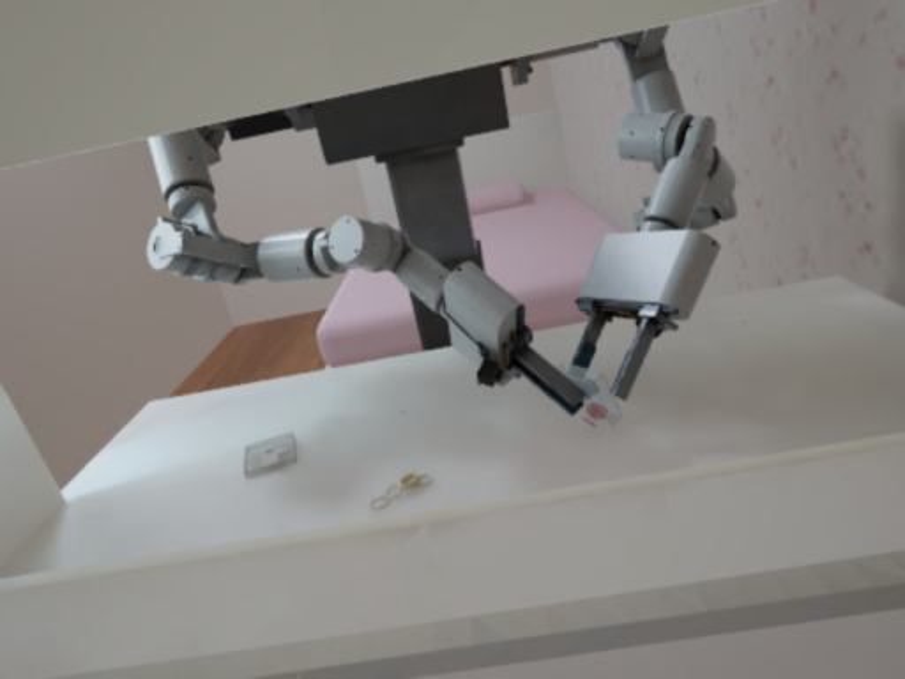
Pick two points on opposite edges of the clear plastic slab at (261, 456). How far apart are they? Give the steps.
Real size: about 6.9 cm
Edge pixels: (243, 463), (296, 445)
Apparent size = sqrt((296 - 243)^2 + (463 - 445)^2) = 56 px
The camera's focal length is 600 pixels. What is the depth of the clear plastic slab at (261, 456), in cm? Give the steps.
Depth = focal length * real size / apparent size = 600 * 6.9 / 56 = 73.9 cm
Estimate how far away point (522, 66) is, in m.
0.93
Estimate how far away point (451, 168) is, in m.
1.00
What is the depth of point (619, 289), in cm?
69.6
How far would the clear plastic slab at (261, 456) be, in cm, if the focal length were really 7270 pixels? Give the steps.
Depth = focal length * real size / apparent size = 7270 * 6.9 / 56 = 895.8 cm
